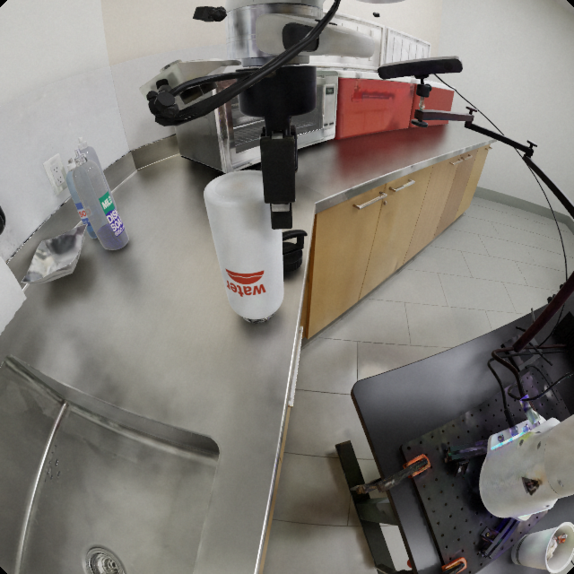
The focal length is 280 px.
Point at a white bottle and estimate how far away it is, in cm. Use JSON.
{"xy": [251, 263], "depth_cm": 33.3}
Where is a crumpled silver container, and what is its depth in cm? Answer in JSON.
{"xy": [63, 247], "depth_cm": 58.4}
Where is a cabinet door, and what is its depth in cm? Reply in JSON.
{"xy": [442, 186], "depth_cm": 137.5}
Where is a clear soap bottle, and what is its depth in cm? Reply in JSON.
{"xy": [96, 196], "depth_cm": 47.8}
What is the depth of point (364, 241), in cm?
109.3
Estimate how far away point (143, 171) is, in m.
0.941
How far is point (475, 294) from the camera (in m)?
1.597
